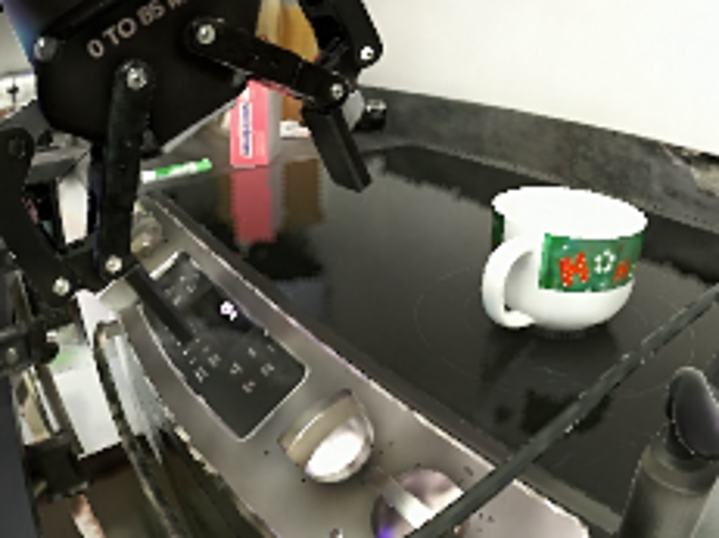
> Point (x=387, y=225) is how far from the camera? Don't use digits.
Six hundred thirty-eight millimetres
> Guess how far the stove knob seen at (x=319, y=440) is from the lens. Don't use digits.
Three hundred eleven millimetres
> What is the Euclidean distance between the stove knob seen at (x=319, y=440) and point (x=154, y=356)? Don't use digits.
Two hundred thirty-eight millimetres
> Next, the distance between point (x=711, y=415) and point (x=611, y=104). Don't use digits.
Eight hundred eleven millimetres
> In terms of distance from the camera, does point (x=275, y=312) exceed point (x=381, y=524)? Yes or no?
Yes
